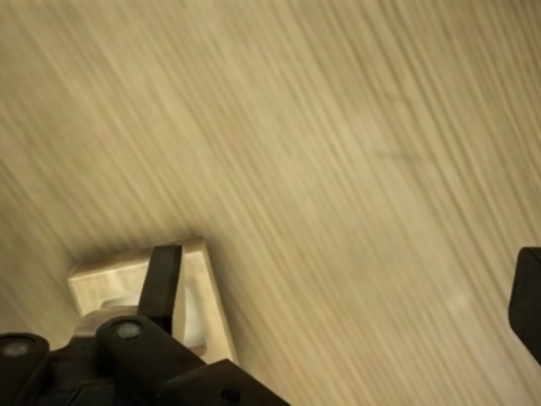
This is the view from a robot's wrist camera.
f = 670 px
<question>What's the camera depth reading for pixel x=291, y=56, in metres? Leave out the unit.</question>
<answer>0.235</answer>
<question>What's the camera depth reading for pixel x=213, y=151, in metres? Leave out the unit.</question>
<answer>0.248</answer>
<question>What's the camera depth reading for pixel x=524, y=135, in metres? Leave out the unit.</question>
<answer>0.245</answer>
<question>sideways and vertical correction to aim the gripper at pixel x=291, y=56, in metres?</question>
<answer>left 0.006; up 0.040</answer>
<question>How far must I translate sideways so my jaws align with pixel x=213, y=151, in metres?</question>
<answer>left 0.033</answer>
